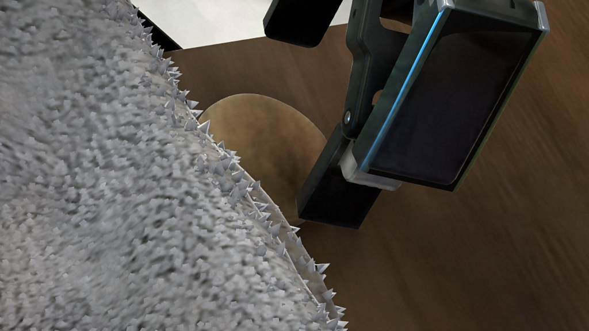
Measured from the camera, the spot at (x=67, y=299) is 25.1 cm away.
Measured from the camera, the spot at (x=106, y=135) is 27.8 cm away.
Measured from the camera, the spot at (x=160, y=311) is 24.4 cm away.
Measured from the camera, the spot at (x=450, y=37) is 33.9 cm away.
Measured from the camera, the spot at (x=9, y=258) is 25.9 cm away.
